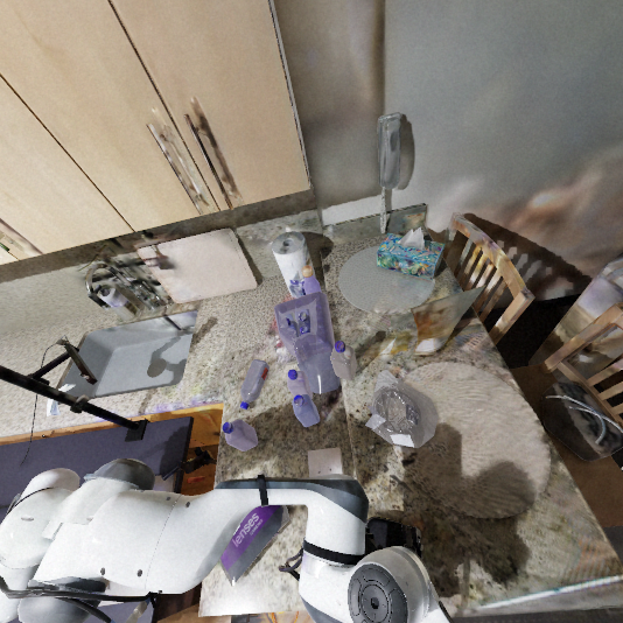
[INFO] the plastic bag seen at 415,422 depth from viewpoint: 76.7 cm
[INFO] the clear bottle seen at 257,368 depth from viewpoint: 106.5 cm
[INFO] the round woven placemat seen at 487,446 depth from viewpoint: 73.5 cm
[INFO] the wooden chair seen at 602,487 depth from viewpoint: 87.4 cm
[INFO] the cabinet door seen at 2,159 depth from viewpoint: 62.0 cm
